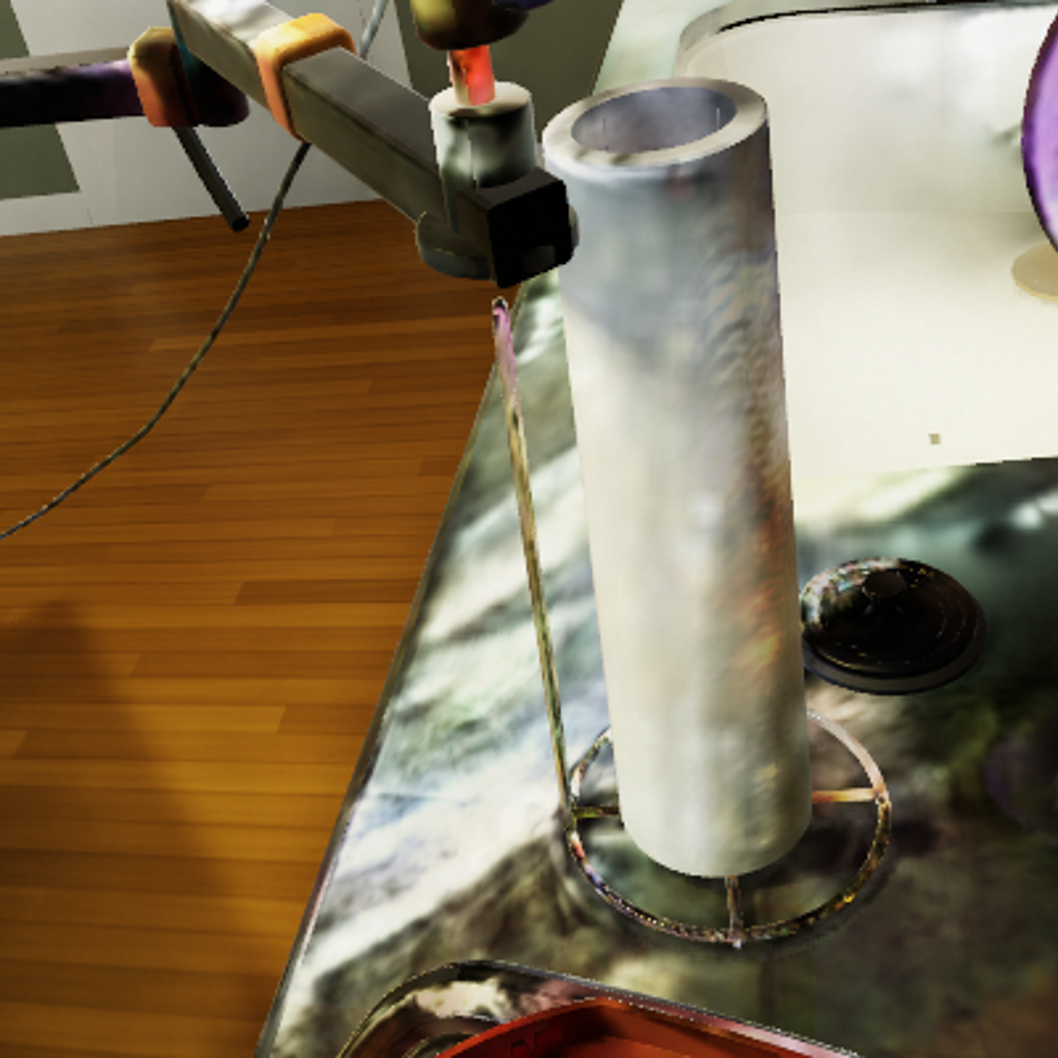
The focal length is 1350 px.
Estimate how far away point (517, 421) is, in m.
0.428
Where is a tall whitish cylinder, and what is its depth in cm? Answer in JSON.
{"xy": [646, 350], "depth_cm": 38.0}
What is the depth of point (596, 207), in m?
0.361
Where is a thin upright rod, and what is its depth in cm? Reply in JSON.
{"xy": [538, 596], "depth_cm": 47.1}
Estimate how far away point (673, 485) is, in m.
0.406
